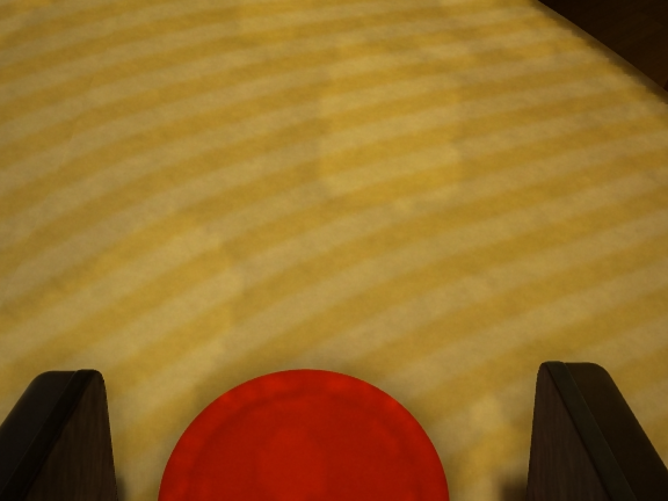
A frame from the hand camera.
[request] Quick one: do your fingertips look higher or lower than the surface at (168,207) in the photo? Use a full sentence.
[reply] In the photo, the fingertips appear lower than the surface at (168,207).
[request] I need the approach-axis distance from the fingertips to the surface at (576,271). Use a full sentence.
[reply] The axial distance from the jaws to the surface at (576,271) is 3.5 centimetres.
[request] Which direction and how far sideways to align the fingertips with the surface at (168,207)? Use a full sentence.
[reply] Laterally, the surface at (168,207) lies away from the gripper tips by 2.3 centimetres to the left.
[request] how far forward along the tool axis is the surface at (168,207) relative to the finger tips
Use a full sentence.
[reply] The fingertips would draw even with the surface at (168,207) after a forward move of 4.2 centimetres.
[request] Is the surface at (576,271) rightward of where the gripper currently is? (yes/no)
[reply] Yes
